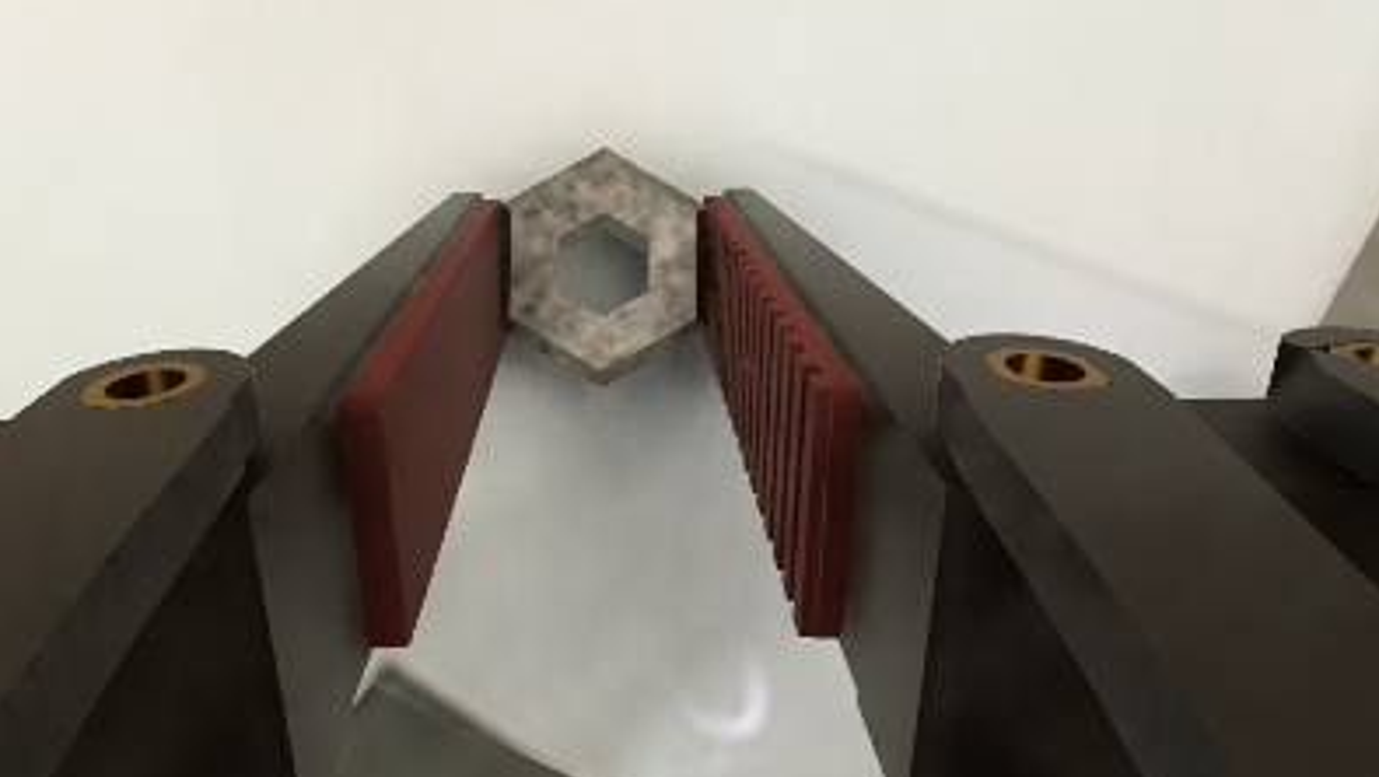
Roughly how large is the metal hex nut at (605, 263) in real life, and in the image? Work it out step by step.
True size ≈ 3.4 cm
Opposite edges: (605, 147), (605, 387)
Size in pixels = 387 - 147 = 240 px
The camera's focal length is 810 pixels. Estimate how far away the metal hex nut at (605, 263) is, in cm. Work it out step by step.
Distance = focal length * true size / size in pixels = 810 * 3.4 / 240 = 11.5 cm
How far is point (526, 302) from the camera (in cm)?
11.4
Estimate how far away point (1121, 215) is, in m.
0.131
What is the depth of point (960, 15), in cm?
13.4
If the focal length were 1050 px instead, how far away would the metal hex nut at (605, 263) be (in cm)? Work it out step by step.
Distance = focal length * true size / size in pixels = 1050 * 3.4 / 240 = 14.9 cm
